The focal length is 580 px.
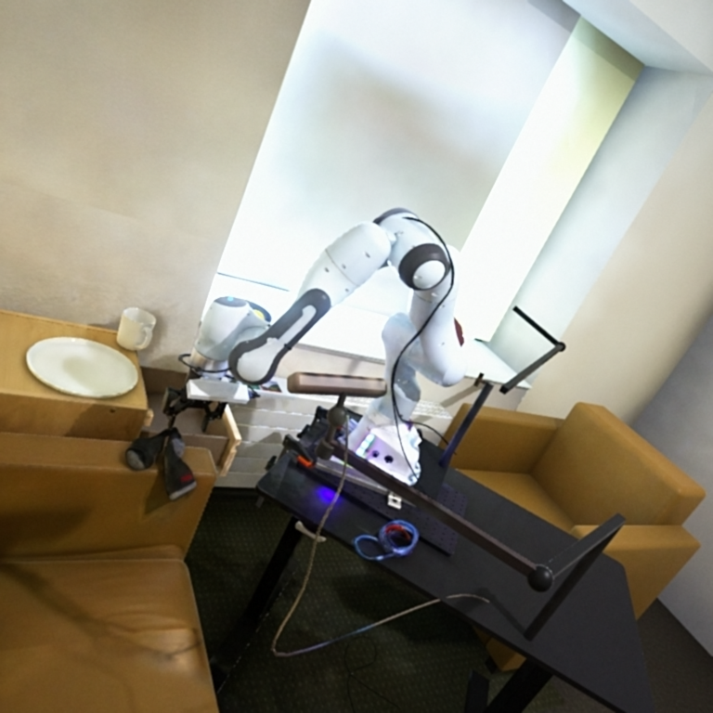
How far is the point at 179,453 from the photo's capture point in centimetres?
140.0

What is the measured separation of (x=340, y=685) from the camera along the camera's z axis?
1864 mm

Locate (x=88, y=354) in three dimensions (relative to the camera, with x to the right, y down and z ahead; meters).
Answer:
(-0.719, -0.006, 1.550)

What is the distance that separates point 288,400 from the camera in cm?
210.7

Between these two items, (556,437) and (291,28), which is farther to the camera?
(556,437)

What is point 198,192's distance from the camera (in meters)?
1.717

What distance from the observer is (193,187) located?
1704mm

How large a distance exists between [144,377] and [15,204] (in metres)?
0.594

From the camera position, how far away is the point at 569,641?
52.86 inches

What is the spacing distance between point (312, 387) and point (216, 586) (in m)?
1.416

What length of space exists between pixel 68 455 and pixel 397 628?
4.759 feet

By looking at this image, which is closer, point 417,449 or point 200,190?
point 417,449

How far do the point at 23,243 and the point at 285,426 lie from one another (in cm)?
104.0

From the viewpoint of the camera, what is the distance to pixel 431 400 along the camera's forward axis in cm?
260.2

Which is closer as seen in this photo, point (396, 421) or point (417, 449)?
point (396, 421)

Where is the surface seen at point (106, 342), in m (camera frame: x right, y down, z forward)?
(-0.717, -0.041, 1.654)

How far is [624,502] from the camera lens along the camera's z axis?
234.5 cm
